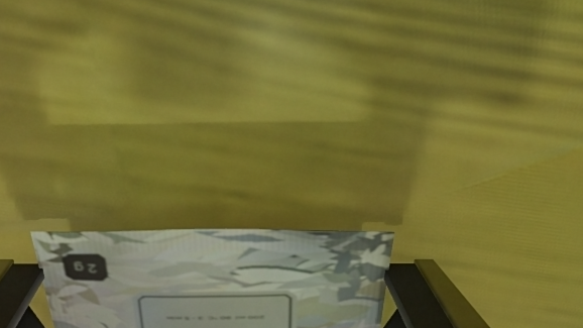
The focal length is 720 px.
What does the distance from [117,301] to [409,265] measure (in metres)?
0.067

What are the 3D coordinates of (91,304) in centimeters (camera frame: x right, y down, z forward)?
(-4.7, 3.3, 16.8)

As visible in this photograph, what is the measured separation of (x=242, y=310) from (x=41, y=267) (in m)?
0.047

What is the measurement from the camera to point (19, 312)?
0.143 m

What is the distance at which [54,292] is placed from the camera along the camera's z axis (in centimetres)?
16.5

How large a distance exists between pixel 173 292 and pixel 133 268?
0.43 inches

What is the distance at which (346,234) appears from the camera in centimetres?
15.8

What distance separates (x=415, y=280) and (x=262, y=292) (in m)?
0.034

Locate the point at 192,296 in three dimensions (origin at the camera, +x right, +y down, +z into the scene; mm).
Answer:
(-23, 30, 166)

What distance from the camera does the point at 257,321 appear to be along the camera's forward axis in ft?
0.564

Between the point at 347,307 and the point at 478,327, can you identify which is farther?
the point at 347,307

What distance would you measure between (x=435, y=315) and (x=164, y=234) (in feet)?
0.189

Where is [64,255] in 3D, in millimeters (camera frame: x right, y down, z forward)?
(-50, 21, 158)

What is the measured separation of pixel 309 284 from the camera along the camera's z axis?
16.6 cm

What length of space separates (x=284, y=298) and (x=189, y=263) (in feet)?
0.078

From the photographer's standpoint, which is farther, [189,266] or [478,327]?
[189,266]

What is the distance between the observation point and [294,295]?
16.8 centimetres

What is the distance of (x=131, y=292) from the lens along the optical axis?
0.165 meters

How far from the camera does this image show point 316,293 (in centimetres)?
16.8

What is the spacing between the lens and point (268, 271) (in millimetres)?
163

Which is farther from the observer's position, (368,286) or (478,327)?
(368,286)
